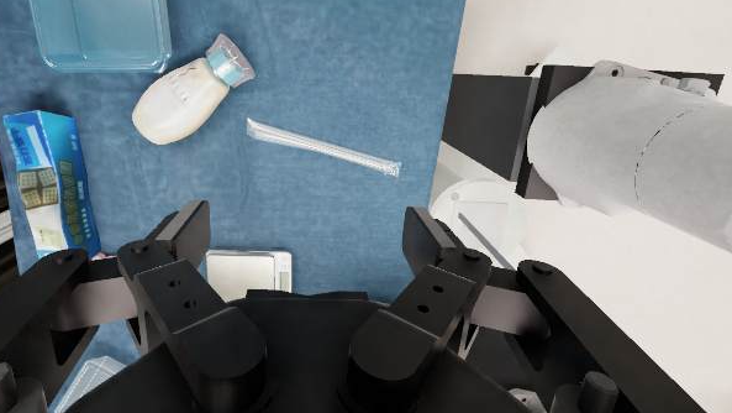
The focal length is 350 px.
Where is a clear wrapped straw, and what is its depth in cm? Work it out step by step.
Location: (268, 130)
Edges: (246, 127), (399, 171)
Span in the image = √((399 − 246)² + (171 − 127)²) = 159 px
Real span ≈ 21.0 cm
Distance = focal length × real span / span in the image = 350 × 21.0 / 159 = 46.2 cm
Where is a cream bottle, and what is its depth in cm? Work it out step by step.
Location: (187, 110)
Edges: (144, 137), (210, 70)
Span in the image = √((210 − 144)² + (137 − 70)²) = 94 px
Real span ≈ 11.5 cm
Distance = focal length × real span / span in the image = 350 × 11.5 / 94 = 42.8 cm
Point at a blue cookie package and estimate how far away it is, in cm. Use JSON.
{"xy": [51, 179], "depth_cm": 43.6}
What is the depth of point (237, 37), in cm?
42.7
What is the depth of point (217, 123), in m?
0.46
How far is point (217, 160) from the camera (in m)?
0.47
